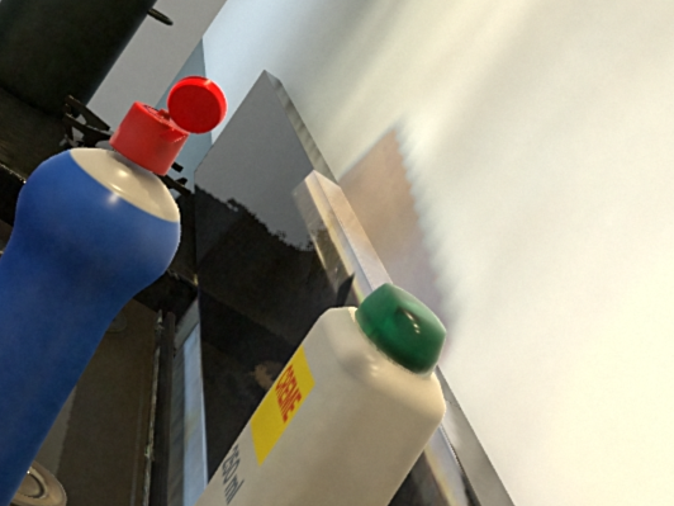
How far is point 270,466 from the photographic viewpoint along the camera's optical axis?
1.421 ft

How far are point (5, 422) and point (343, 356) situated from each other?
17.8cm

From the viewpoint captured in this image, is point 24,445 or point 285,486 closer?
point 285,486

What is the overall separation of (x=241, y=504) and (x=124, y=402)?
27.08 inches

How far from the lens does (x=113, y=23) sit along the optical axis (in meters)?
1.751

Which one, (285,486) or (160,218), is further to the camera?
(160,218)

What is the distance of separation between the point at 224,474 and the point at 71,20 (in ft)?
4.434

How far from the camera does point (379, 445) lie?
1.397 feet

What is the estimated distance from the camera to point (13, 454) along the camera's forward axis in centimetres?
54.6

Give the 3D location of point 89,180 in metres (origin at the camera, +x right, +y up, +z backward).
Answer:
(-0.097, 0.029, -0.520)

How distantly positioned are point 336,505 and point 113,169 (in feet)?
0.579

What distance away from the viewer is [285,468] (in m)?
0.428

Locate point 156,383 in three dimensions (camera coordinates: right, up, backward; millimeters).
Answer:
(-161, -117, -1188)

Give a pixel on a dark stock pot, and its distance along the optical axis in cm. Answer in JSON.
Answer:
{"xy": [69, 27], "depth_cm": 172.8}

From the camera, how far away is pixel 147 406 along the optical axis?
3.719 ft

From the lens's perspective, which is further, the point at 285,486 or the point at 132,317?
the point at 132,317

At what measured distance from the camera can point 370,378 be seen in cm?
42.1

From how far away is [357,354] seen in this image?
42.7cm
